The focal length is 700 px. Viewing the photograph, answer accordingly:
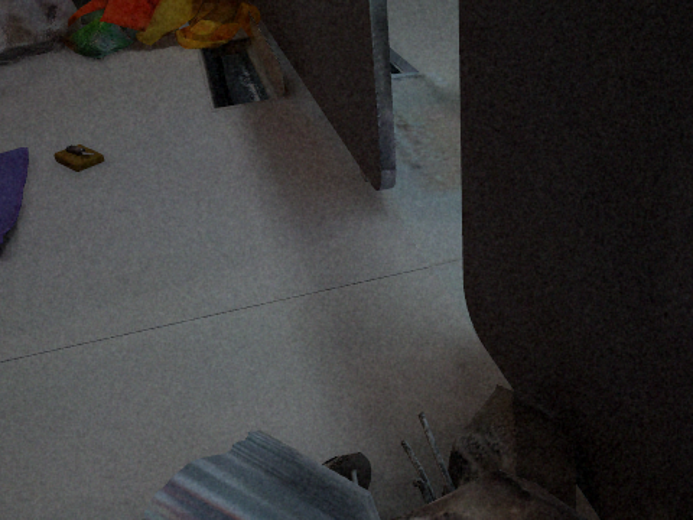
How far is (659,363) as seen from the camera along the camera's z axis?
0.290 m

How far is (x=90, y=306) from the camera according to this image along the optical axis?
631 mm

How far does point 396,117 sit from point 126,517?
65.7cm

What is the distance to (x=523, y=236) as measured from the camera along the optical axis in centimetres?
39.6

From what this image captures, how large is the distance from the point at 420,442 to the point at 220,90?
31.89 inches

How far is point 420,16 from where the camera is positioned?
4.549ft

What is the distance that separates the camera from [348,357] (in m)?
0.540

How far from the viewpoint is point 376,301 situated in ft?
1.962

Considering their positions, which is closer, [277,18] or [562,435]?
[562,435]

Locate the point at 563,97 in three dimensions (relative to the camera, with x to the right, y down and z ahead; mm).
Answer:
(99, -74, 318)

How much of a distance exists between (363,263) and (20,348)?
0.304 m

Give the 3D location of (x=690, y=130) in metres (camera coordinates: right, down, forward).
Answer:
(0.118, -0.044, 0.239)

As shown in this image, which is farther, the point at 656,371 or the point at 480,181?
the point at 480,181

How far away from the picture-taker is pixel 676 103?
24.4 cm

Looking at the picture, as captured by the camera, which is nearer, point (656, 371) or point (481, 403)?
point (656, 371)

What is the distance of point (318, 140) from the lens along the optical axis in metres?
0.904

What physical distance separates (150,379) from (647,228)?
391 millimetres
